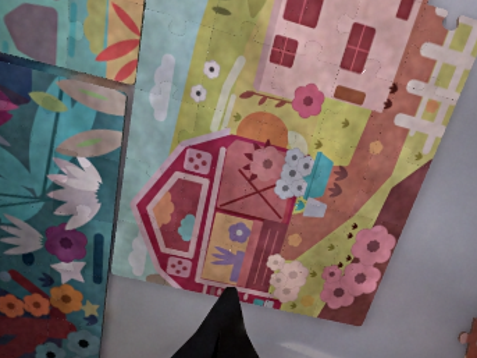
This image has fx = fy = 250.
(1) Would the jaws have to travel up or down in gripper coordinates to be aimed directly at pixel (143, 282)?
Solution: down
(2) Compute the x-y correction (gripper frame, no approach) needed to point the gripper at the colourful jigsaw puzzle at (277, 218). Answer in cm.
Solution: 2.9 centimetres to the right and 1.7 centimetres down
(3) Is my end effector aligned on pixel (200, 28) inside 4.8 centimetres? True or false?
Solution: false
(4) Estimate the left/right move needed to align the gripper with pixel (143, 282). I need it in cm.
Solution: 8.9 centimetres to the left
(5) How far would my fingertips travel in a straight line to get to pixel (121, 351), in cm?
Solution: 20.5 centimetres
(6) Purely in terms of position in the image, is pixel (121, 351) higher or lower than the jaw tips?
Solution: lower
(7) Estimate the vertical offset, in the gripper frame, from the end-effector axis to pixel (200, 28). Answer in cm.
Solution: 11.7 centimetres up
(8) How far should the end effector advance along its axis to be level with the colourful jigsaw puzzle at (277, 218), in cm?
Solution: 10.0 centimetres
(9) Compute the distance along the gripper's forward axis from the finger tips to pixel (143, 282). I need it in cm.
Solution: 8.9 centimetres
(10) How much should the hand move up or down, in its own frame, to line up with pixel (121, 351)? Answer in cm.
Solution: 15.0 centimetres down
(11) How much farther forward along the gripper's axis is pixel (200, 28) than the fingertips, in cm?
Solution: 12.6 centimetres
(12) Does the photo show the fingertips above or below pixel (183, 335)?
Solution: above
